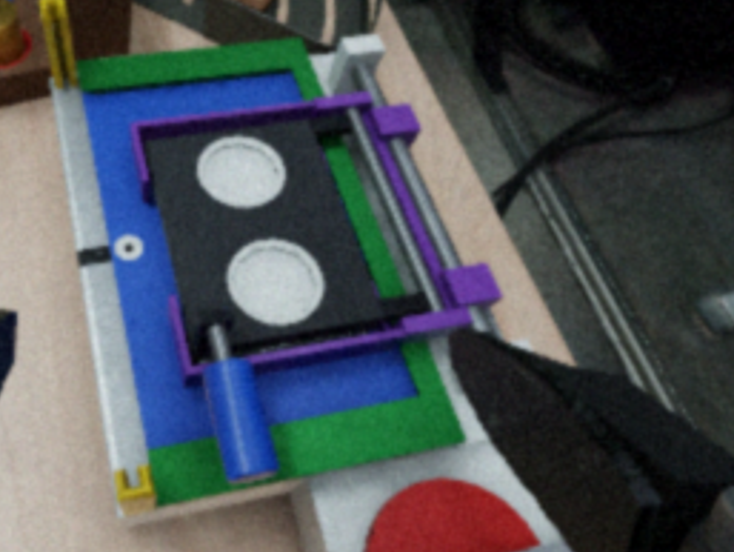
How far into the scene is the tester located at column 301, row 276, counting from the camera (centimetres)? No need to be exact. About 28 centimeters.
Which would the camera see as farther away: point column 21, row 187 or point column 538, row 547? Point column 21, row 187.
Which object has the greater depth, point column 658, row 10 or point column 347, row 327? Point column 658, row 10.
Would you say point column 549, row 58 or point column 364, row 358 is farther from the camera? Point column 549, row 58.
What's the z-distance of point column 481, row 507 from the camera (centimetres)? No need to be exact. About 28 centimeters.
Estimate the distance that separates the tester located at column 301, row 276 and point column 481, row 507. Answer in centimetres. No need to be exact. About 14 centimeters.
